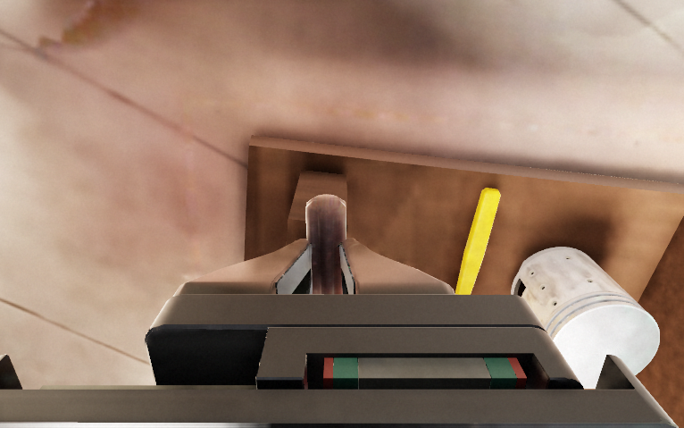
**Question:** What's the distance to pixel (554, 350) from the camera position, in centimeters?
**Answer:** It's 6.5 centimeters away.

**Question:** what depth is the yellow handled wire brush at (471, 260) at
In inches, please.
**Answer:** 9.9 inches, roughly.

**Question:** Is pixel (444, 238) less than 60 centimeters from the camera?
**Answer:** Yes

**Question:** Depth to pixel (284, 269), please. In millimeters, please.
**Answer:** Depth: 98 millimeters.

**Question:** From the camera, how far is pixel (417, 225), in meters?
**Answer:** About 0.250 meters from the camera.

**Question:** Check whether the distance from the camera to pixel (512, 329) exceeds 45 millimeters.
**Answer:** Yes

